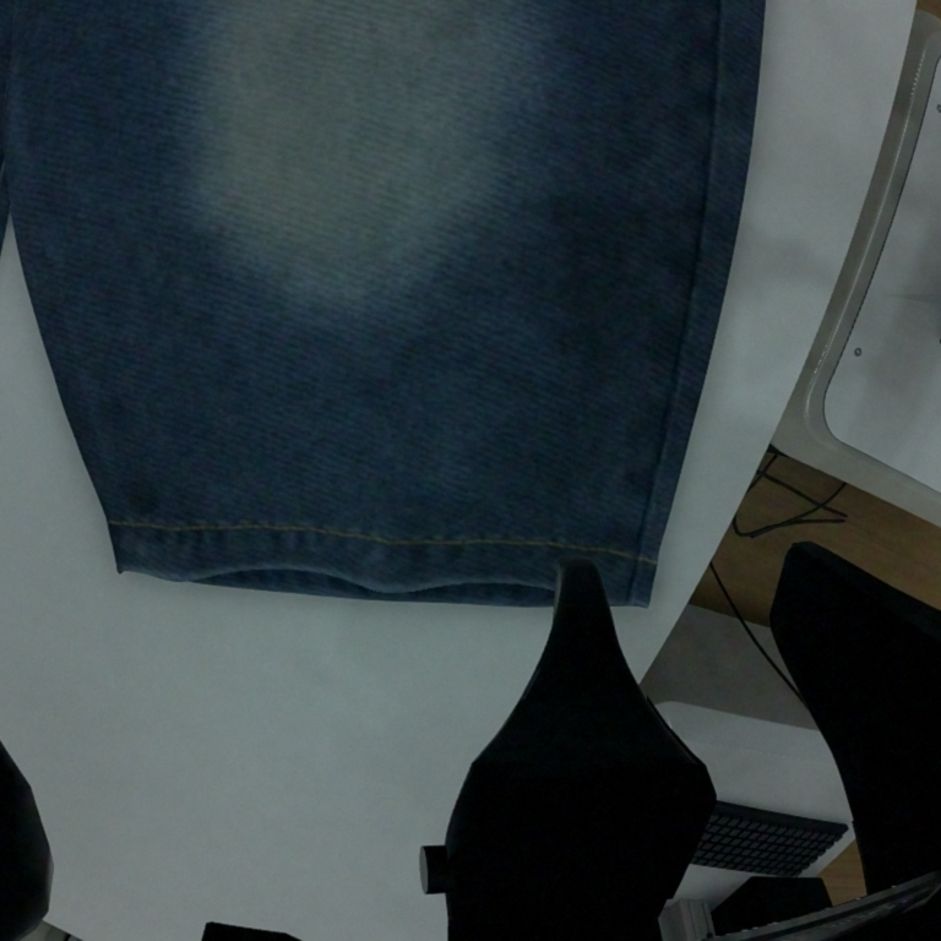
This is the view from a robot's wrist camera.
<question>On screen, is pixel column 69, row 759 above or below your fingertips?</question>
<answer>below</answer>
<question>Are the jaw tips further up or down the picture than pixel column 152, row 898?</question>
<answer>up</answer>
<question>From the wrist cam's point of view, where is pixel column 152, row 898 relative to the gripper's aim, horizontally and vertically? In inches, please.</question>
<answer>left by 9.8 in and down by 12.2 in</answer>
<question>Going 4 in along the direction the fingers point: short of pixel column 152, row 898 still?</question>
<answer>no</answer>
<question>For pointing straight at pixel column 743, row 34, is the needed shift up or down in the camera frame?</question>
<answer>up</answer>
